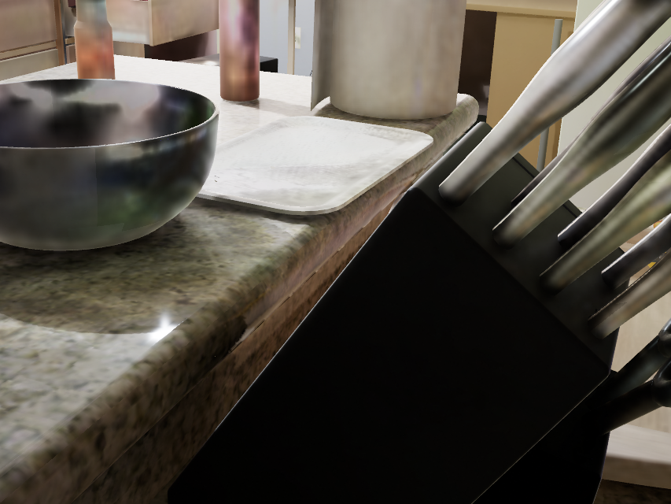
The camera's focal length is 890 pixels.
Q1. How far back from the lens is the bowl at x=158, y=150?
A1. Around 52.0 cm.

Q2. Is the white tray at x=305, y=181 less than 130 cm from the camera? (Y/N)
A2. Y.

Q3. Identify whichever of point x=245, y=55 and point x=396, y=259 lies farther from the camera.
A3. Point x=245, y=55.

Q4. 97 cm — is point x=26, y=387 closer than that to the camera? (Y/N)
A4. Y.

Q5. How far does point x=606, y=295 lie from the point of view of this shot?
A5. Around 40.1 cm.

